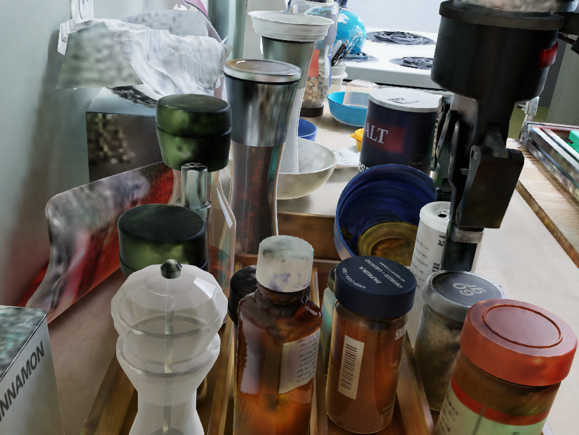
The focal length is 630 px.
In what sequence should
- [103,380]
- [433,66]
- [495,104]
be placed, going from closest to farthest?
1. [103,380]
2. [495,104]
3. [433,66]

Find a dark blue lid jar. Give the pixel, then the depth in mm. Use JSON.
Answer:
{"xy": [371, 320], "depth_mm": 373}

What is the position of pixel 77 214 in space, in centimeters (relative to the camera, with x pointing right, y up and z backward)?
(-15.3, 0.2, -45.7)

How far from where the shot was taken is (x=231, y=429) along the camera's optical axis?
403 millimetres

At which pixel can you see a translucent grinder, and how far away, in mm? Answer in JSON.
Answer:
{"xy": [151, 312], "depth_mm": 300}

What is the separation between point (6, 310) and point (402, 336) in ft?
0.736

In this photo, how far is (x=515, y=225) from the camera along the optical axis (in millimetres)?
765

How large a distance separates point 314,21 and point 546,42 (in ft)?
1.259

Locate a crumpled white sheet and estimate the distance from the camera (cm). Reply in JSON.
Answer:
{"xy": [178, 63], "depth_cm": 61.8}

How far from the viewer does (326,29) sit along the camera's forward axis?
684 millimetres

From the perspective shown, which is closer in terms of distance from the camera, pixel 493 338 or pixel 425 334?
pixel 493 338

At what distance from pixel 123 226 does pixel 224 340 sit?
0.113 meters

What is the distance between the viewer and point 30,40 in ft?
1.636

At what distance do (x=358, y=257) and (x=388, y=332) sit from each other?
0.172ft

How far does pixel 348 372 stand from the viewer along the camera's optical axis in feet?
1.285

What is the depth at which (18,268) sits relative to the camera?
20.23 inches

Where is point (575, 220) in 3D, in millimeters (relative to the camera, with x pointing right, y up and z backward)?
(420, -4, -931)

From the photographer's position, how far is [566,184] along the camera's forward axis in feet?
3.387

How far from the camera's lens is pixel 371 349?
38.0 cm

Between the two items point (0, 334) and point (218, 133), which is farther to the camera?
point (218, 133)
